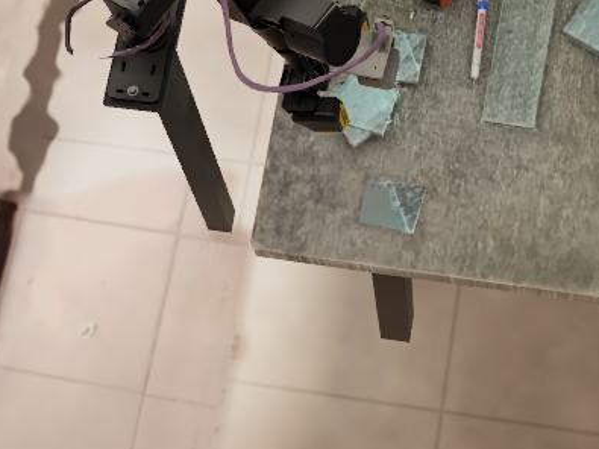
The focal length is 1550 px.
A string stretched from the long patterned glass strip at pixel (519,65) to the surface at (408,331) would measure 72 cm.
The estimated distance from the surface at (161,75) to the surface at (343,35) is 46 cm.
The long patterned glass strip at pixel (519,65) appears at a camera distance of 199 cm.
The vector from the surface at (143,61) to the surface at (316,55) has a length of 47 cm.
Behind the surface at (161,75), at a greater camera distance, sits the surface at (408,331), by 57 cm.
